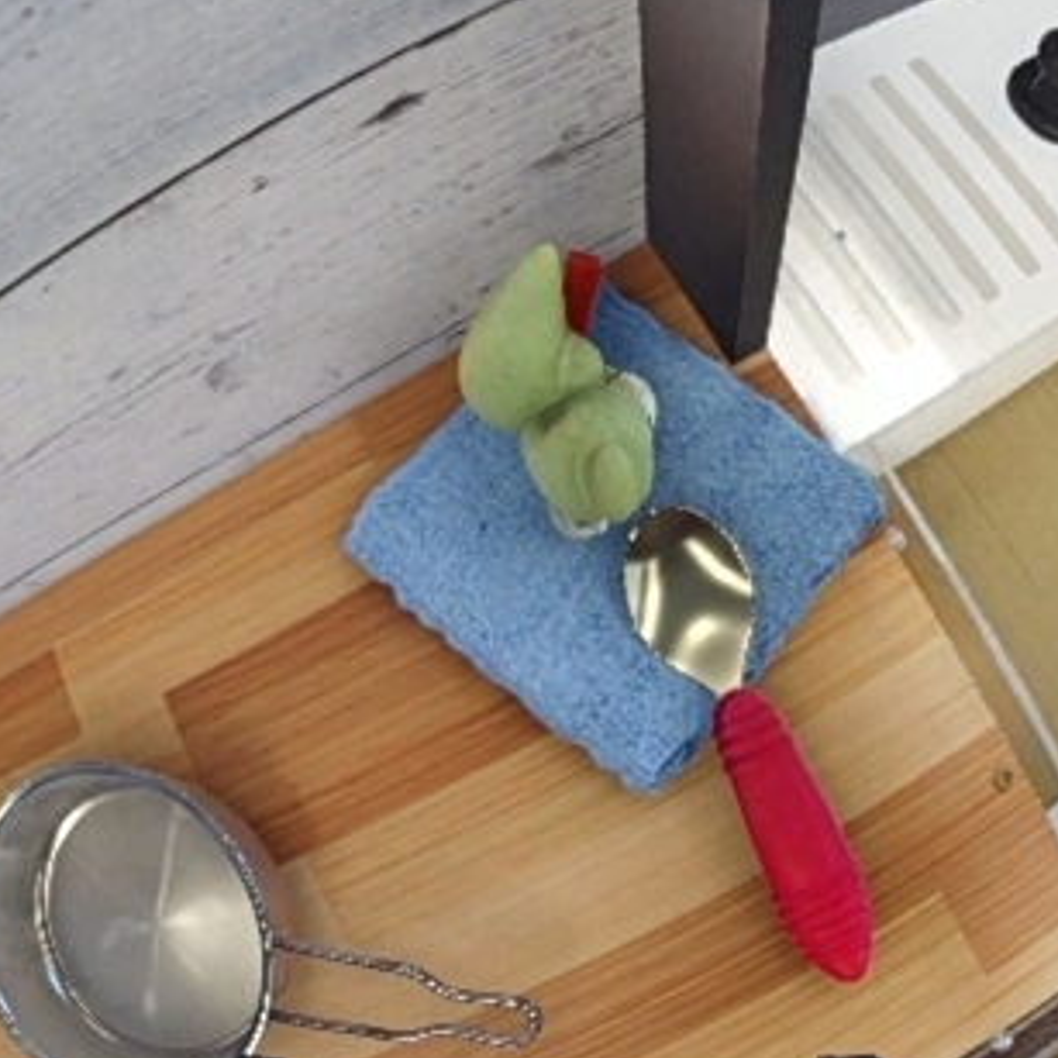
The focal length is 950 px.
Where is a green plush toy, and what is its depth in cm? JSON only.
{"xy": [522, 360], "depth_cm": 20.7}
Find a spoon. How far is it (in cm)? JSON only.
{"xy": [711, 577], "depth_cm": 23.4}
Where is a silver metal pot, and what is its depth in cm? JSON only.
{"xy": [101, 973], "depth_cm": 23.0}
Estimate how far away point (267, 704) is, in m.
0.249
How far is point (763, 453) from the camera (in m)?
0.243
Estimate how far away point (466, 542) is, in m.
0.247
